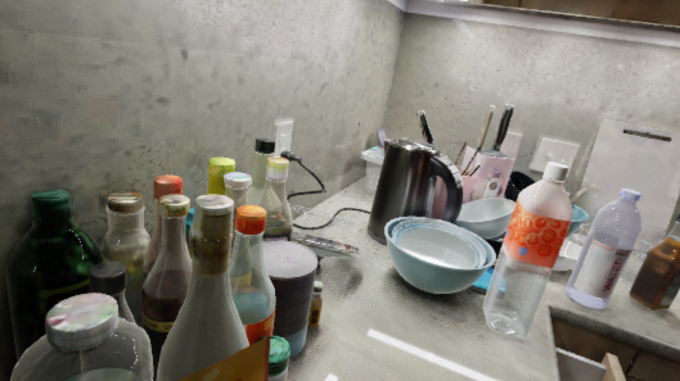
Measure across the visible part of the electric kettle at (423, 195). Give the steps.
Real size ≈ 20.1 cm
Edge pixels: (376, 186), (462, 203)
Size in pixels = √((462 − 376)² + (203 − 186)²) = 88 px
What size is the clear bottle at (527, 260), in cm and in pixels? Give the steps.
Real size ≈ 30.2 cm
Edge pixels: (503, 333), (559, 164)
Size in pixels = √((559 − 503)² + (333 − 164)²) = 178 px
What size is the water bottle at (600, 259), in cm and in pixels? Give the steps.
Real size ≈ 25.4 cm
Edge pixels: (581, 303), (633, 190)
Size in pixels = √((633 − 581)² + (303 − 190)²) = 124 px
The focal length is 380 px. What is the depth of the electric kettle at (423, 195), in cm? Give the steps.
Distance = focal length × real size / size in pixels = 380 × 20.1 / 88 = 86.8 cm
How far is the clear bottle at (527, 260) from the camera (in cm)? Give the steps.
Distance = focal length × real size / size in pixels = 380 × 30.2 / 178 = 64.5 cm
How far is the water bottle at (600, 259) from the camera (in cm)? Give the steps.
Distance = focal length × real size / size in pixels = 380 × 25.4 / 124 = 77.8 cm
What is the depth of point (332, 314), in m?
0.64
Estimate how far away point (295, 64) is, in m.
0.77
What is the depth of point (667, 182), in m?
1.14
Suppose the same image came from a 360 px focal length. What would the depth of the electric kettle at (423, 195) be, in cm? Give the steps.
Distance = focal length × real size / size in pixels = 360 × 20.1 / 88 = 82.2 cm
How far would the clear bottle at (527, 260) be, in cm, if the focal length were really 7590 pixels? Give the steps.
Distance = focal length × real size / size in pixels = 7590 × 30.2 / 178 = 1287.7 cm
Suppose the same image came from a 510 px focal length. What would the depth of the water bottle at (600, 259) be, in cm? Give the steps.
Distance = focal length × real size / size in pixels = 510 × 25.4 / 124 = 104.5 cm
